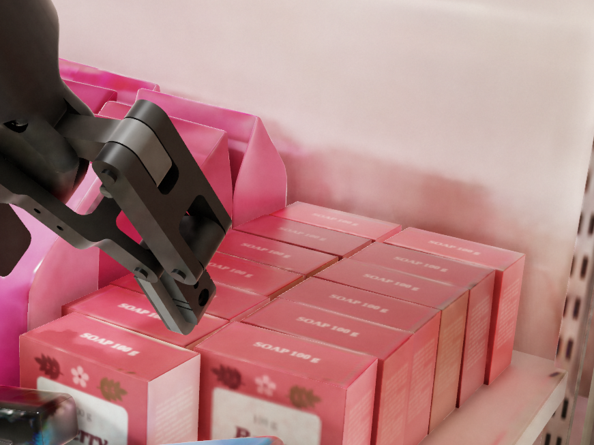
camera range to the red carton located at (374, 275): 55.6 centimetres.
farther from viewpoint the point at (108, 311) vs the point at (24, 27): The point at (108, 311).
the point at (189, 311) camera range: 37.3 centimetres.
nearer to lens (the point at (133, 116) / the point at (505, 273)): The point at (133, 116).
